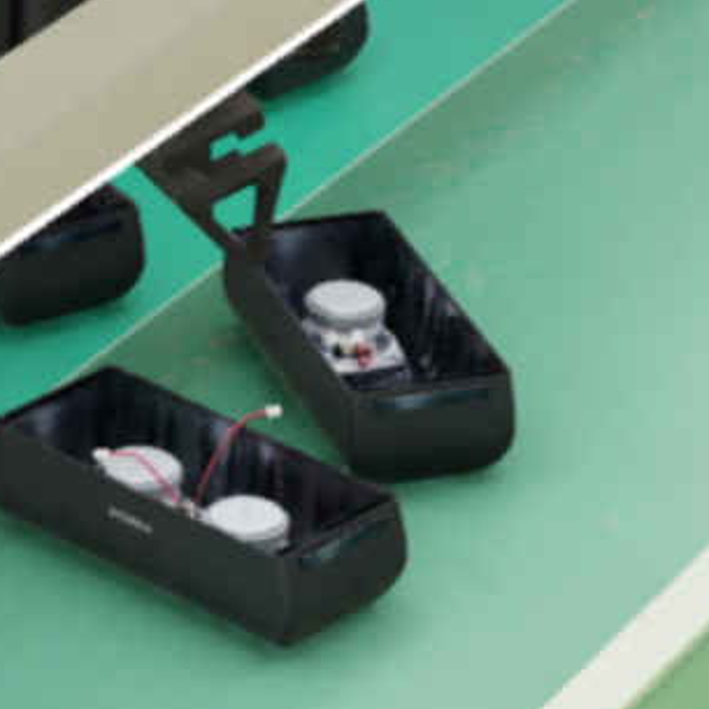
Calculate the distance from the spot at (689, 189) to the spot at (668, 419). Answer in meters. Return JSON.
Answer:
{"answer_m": 0.31}
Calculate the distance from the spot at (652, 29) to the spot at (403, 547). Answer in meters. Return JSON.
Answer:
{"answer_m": 0.79}
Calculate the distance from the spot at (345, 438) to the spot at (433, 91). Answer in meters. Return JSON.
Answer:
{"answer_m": 0.54}
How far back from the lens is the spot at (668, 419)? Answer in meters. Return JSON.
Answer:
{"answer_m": 3.40}
